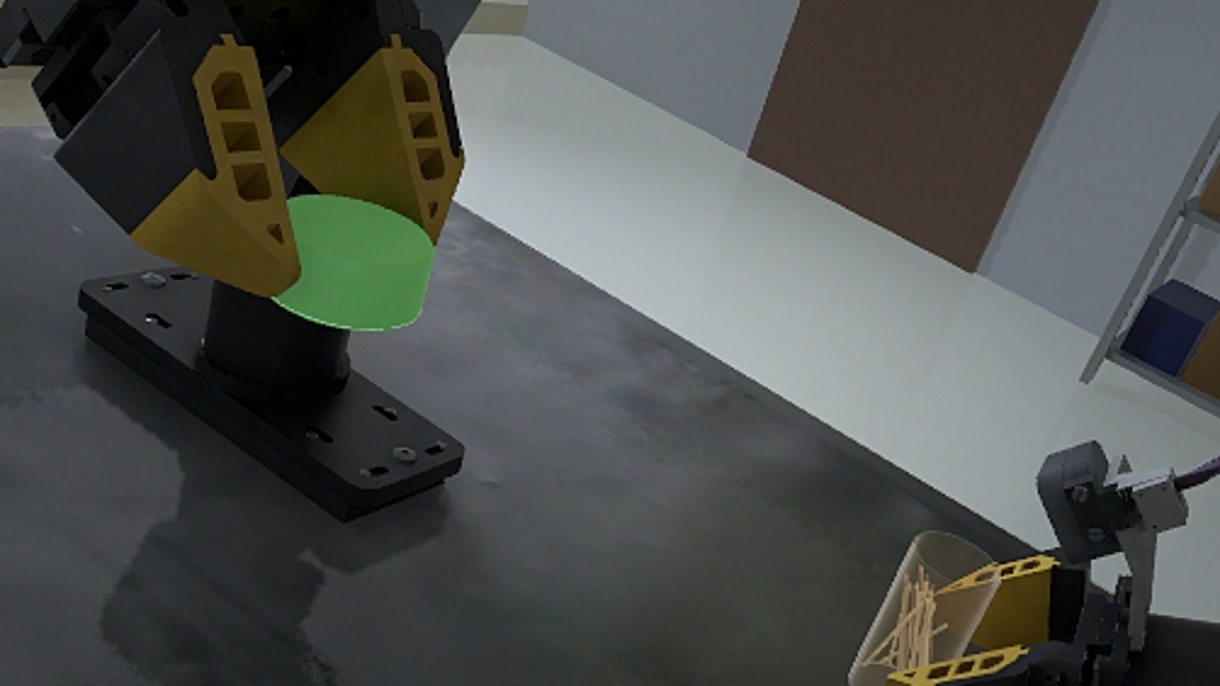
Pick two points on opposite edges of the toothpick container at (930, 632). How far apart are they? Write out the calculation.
Physical size ≈ 4.0 cm
Endpoints: (882, 608), (964, 649)
Apparent size = √((964 - 882)² + (649 - 608)²) = 92 px
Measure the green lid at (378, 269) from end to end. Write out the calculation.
Physical size ≈ 3.7 cm
Endpoints: (299, 255), (429, 278)
Apparent size = √((429 - 299)² + (278 - 255)²) = 132 px
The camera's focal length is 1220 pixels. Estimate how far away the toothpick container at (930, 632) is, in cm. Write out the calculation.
Distance from the camera = focal length × physical size / apparent size = 1220 × 4.0 / 92 = 53.0 cm
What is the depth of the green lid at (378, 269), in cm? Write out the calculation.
Distance from the camera = focal length × physical size / apparent size = 1220 × 3.7 / 132 = 34.2 cm
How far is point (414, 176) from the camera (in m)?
0.372
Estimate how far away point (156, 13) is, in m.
0.308
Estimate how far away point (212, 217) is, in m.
0.317
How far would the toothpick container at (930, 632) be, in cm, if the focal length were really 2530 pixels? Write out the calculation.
Distance from the camera = focal length × physical size / apparent size = 2530 × 4.0 / 92 = 110.0 cm
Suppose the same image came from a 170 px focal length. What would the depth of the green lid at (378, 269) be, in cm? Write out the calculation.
Distance from the camera = focal length × physical size / apparent size = 170 × 3.7 / 132 = 4.8 cm
